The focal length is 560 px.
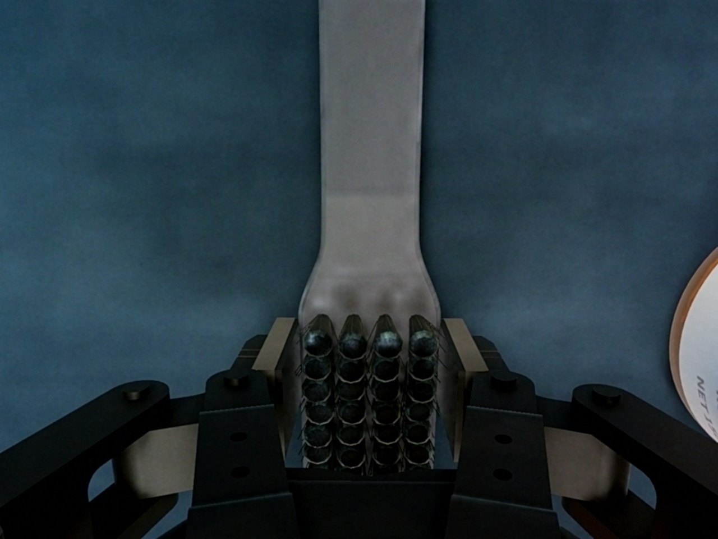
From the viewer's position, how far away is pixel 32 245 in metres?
0.165

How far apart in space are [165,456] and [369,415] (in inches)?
2.52

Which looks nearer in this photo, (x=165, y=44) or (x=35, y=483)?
(x=35, y=483)

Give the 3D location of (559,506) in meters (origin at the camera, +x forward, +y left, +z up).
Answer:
(0.184, -0.066, -0.077)

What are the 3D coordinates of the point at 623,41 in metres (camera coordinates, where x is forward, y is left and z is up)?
(0.149, -0.070, 0.060)

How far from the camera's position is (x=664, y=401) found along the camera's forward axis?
174 mm

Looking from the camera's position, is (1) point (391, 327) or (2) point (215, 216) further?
(2) point (215, 216)

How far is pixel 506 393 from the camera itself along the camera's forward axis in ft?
0.355

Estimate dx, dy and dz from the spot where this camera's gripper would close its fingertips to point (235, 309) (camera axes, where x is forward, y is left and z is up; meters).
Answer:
(0.015, 0.040, 0.012)

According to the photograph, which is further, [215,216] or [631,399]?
[215,216]

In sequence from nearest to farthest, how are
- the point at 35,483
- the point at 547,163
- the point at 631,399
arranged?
the point at 35,483
the point at 631,399
the point at 547,163

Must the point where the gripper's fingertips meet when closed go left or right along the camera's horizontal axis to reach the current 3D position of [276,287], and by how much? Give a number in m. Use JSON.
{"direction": "left", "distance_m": 0.027}

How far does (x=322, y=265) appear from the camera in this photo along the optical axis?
0.474ft

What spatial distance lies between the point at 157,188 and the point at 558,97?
0.375 ft

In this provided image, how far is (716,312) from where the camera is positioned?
0.145 meters

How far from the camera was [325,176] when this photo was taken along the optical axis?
0.144 m

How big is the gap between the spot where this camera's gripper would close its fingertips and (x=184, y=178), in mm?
73

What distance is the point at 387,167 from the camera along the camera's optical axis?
143 millimetres

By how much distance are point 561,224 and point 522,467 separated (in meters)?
0.100

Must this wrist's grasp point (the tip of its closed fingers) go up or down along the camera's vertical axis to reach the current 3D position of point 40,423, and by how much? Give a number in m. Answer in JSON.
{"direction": "down", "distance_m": 0.025}

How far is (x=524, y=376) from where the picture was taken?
115 millimetres

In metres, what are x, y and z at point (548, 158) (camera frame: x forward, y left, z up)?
(0.156, -0.053, 0.031)

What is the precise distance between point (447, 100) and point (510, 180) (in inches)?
1.12

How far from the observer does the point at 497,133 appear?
15.5 centimetres

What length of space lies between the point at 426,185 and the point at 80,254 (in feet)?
0.338

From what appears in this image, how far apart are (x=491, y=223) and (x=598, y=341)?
0.162ft

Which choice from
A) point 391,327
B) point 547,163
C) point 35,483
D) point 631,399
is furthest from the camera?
point 547,163
